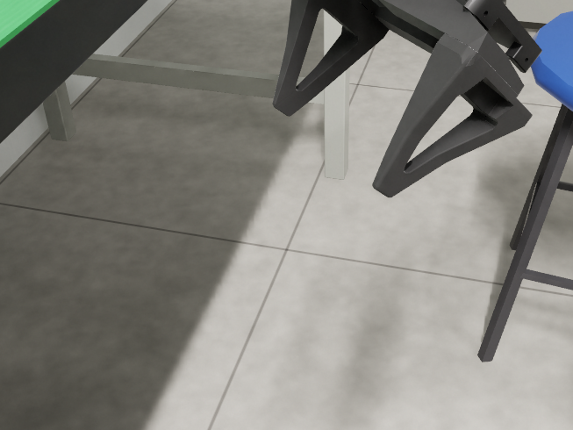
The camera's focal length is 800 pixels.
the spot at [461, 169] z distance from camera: 1.6 m.
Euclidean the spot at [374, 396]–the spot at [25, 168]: 0.9 m.
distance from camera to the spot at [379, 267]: 1.4 m.
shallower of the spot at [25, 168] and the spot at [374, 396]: The spot at [374, 396].
